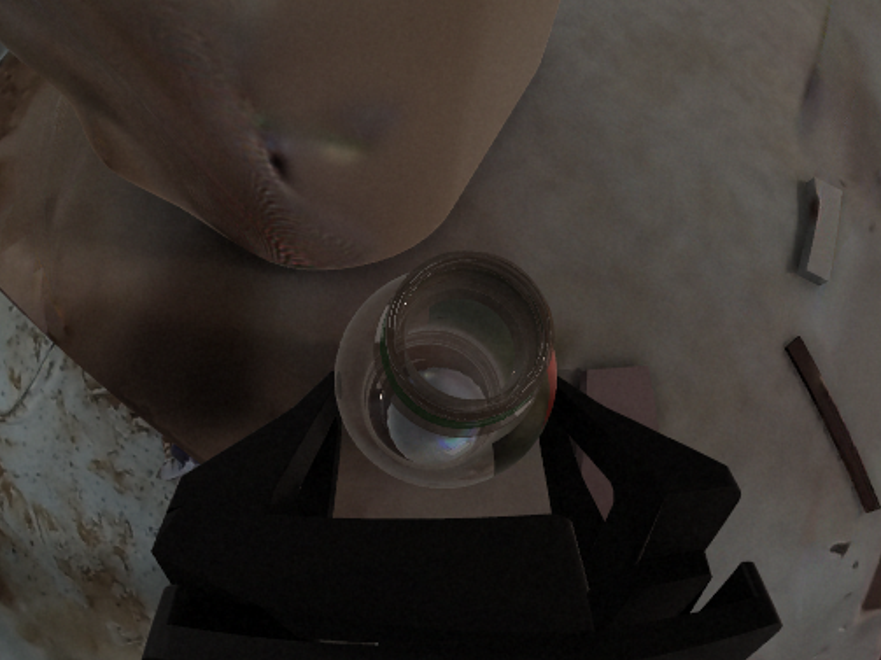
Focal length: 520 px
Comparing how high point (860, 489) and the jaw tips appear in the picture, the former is lower.
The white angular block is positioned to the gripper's right.
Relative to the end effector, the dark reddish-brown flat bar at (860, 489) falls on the right.
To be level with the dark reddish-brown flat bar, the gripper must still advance 36mm.
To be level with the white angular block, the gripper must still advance 156mm.
